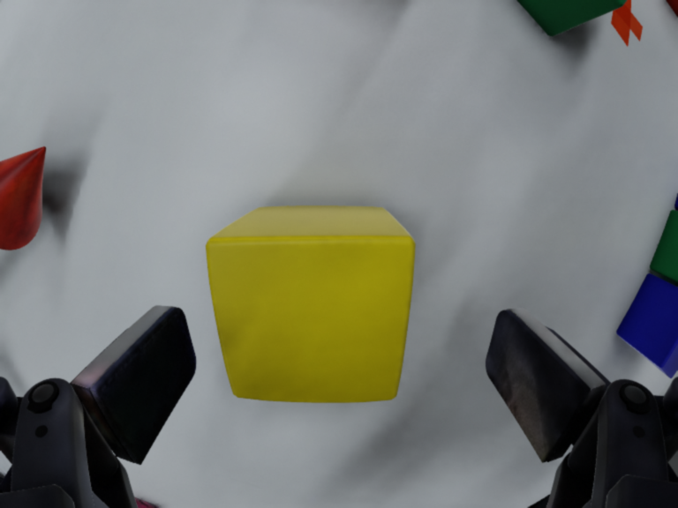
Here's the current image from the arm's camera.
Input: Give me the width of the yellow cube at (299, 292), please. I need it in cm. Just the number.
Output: 4.8
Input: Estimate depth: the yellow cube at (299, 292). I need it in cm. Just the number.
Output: 6.7
